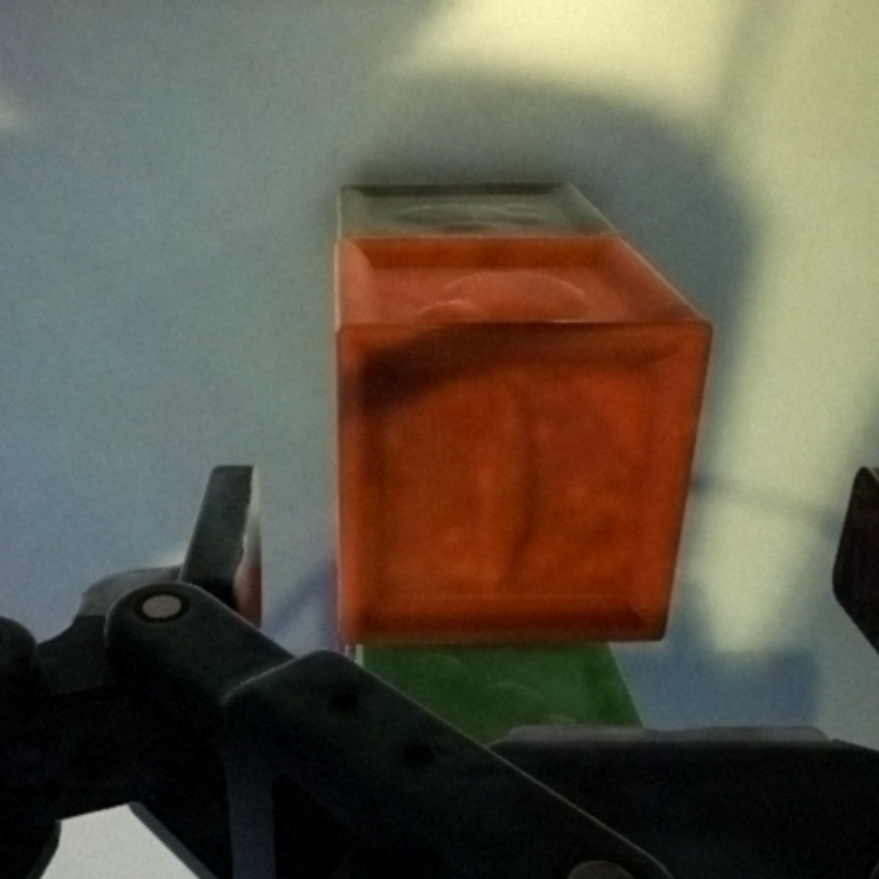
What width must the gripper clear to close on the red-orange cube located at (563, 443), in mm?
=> The red-orange cube located at (563, 443): about 53 millimetres.
